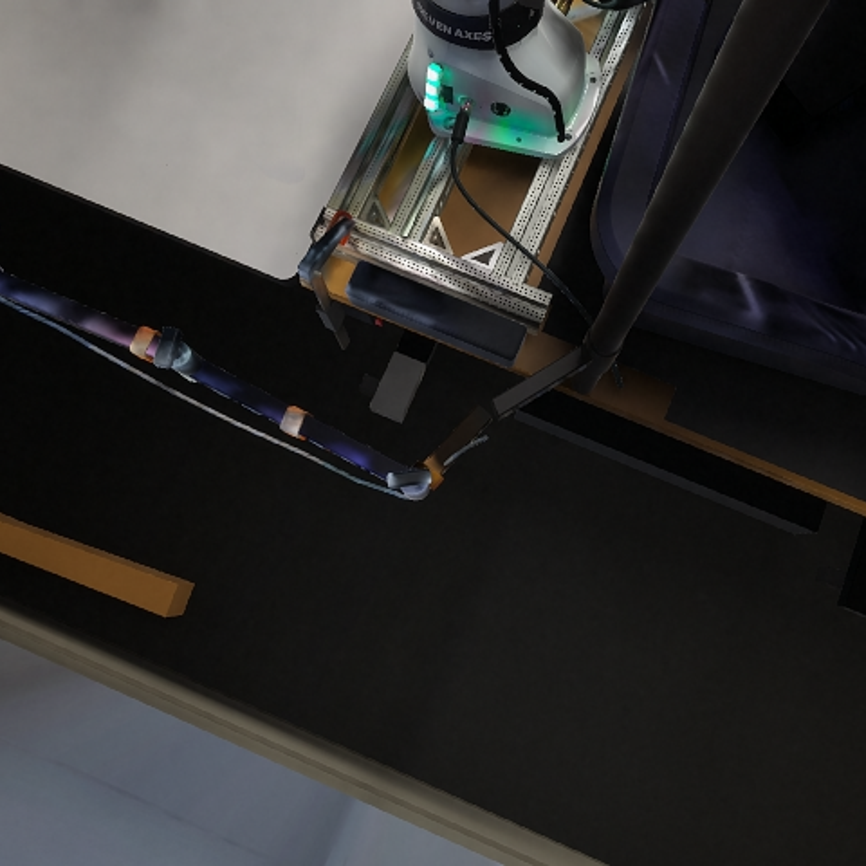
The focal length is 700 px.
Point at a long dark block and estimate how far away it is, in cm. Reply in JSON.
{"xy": [361, 291], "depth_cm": 75.6}
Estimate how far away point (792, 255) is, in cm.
62.3
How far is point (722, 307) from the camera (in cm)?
59.5
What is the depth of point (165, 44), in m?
0.855
